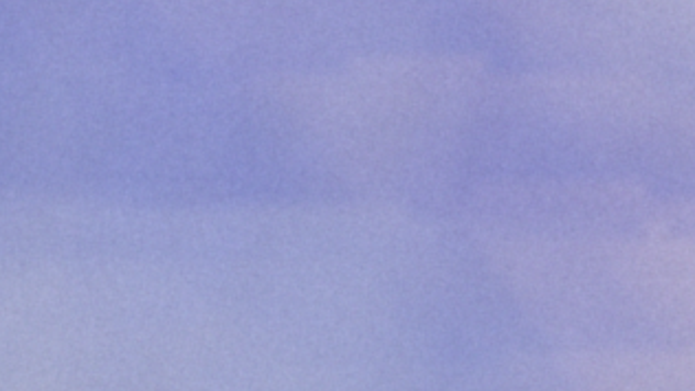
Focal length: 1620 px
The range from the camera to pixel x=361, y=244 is 6 cm.
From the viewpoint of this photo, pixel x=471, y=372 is 6 cm away.
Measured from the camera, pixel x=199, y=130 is 6 cm away.
